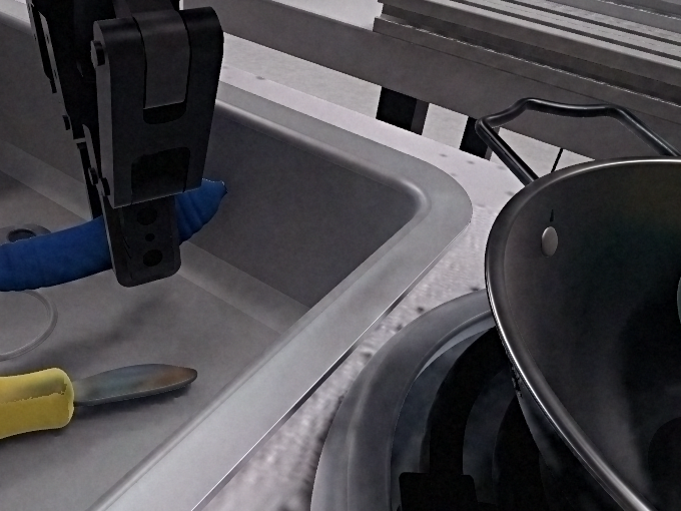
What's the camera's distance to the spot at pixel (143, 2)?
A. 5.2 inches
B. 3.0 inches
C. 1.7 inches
A. 5.2 inches
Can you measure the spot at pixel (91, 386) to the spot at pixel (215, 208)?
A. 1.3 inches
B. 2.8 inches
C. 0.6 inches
B. 2.8 inches
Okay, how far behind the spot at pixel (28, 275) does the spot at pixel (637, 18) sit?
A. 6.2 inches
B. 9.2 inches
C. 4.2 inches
A. 6.2 inches
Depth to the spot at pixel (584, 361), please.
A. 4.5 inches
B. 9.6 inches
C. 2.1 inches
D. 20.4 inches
A. 4.5 inches
